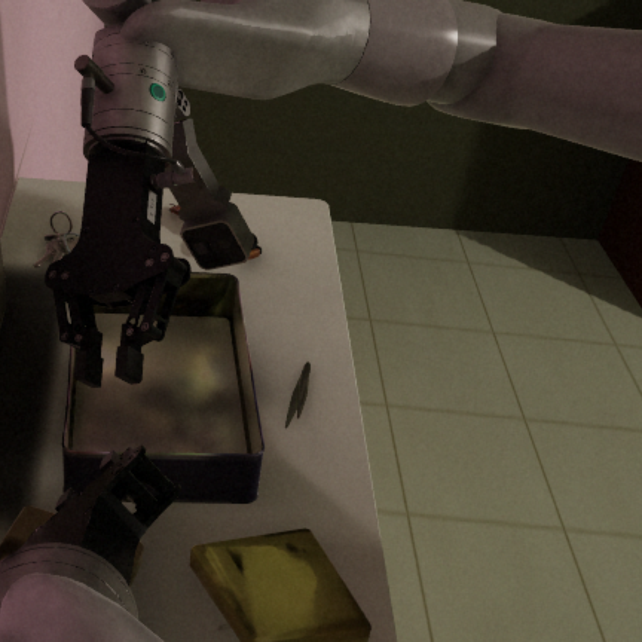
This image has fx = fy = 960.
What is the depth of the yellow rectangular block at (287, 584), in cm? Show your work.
Actual size ~ 9.1 cm
Endpoints: (202, 584), (346, 584)
Size in the image = 346 - 202 = 144 px
Distance from the camera = focal length * actual size / size in the image = 960 * 9.1 / 144 = 60.7 cm
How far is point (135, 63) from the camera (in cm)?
60.9
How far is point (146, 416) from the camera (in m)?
0.745
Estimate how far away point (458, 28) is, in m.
0.744
